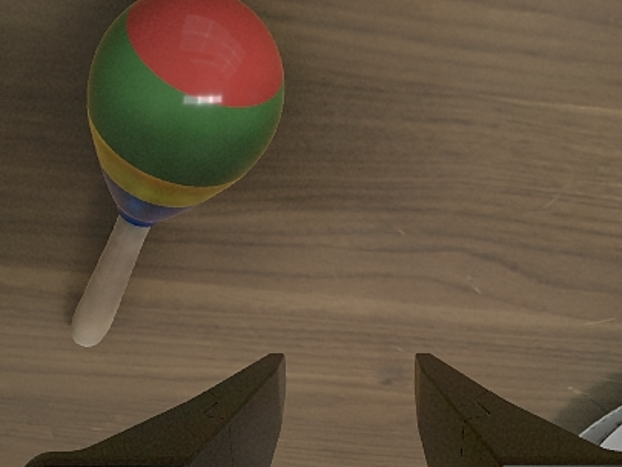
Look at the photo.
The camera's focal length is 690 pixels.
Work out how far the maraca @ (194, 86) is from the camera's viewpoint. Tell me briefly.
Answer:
18.8 cm or so.
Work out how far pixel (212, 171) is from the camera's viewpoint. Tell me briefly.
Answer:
20.6 cm or so.
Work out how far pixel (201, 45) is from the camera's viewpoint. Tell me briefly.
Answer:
18.8 cm or so.
